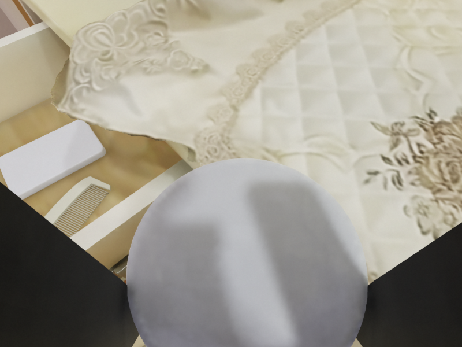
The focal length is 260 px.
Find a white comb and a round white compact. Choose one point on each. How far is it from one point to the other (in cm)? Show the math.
White comb: pixel (55, 217), depth ≈ 28.7 cm
Round white compact: pixel (256, 267), depth ≈ 7.8 cm
Difference in the image plane ≈ 20.8 cm
Depth difference = 28.7 - 7.8 = 20.9 cm
Total distance = sqrt(difference in the image plane^2 + depth difference^2) = sqrt(20.8^2 + 20.9^2) = 29.5 cm
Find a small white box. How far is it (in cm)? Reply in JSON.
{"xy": [43, 170], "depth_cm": 30.9}
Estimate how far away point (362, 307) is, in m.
0.07
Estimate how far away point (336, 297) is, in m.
0.07
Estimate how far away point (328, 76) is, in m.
0.21
